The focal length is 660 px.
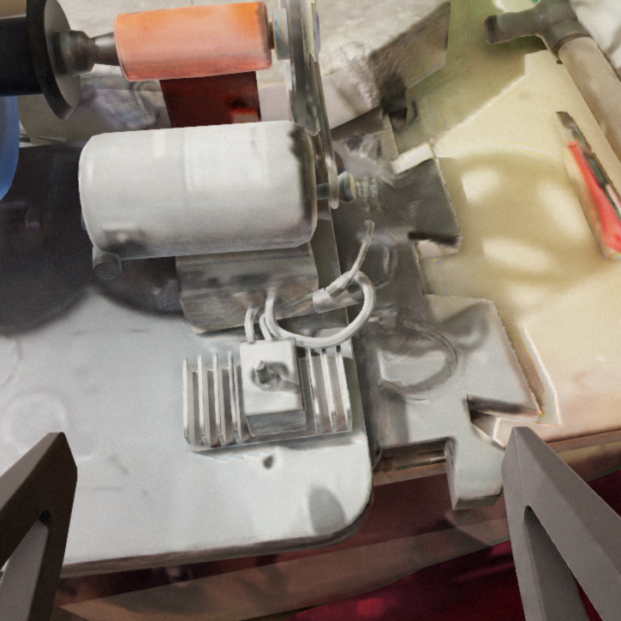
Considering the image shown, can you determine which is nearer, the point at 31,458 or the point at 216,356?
the point at 31,458

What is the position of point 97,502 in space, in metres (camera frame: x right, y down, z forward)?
(-0.108, 0.097, 0.334)

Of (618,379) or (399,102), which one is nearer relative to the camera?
(618,379)

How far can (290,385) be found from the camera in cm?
33.5

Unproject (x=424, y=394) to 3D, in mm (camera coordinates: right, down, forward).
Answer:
(65, 48, 378)

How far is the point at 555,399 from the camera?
1.302ft

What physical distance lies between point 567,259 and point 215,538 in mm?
298

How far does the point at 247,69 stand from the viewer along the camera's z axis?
1.190 ft

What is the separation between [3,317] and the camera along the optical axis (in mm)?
397

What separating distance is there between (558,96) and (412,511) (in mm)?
482

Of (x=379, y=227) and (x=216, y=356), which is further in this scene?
(x=379, y=227)

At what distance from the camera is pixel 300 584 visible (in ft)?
2.924

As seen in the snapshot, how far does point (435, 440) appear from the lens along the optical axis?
360 millimetres

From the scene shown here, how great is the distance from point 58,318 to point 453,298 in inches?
9.54

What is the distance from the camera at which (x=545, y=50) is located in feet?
1.892

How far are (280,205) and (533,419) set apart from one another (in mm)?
190

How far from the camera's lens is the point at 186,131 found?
0.338 meters
